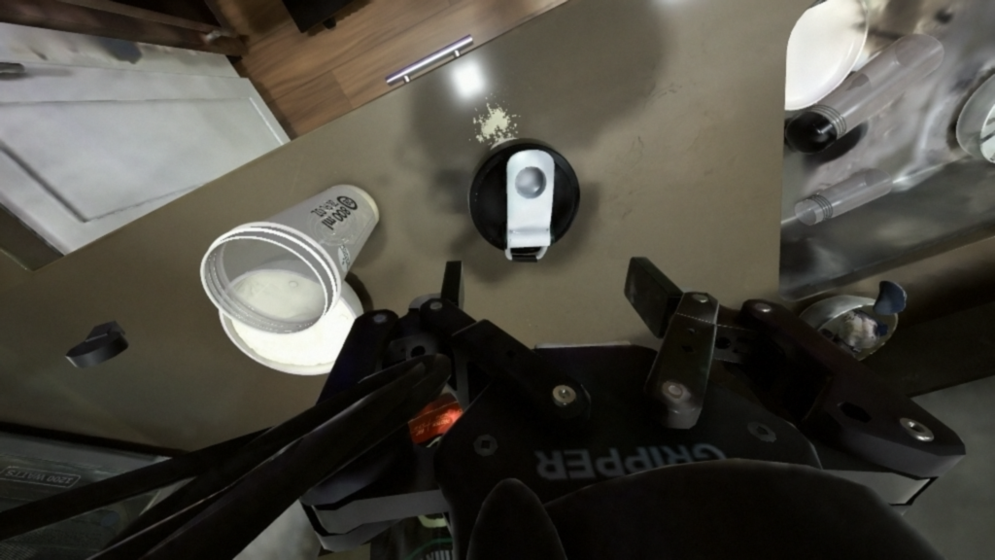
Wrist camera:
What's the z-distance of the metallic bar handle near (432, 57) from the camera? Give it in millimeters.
432mm

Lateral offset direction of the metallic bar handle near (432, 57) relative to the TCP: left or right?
left

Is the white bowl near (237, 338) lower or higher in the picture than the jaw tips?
lower

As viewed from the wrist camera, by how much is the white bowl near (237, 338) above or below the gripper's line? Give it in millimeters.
192mm down

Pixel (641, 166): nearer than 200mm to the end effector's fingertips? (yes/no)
no

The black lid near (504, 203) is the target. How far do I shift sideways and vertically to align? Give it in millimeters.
13mm left, 5mm up

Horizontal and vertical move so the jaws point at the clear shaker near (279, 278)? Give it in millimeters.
227mm left, 75mm down

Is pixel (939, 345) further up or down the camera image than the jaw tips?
down

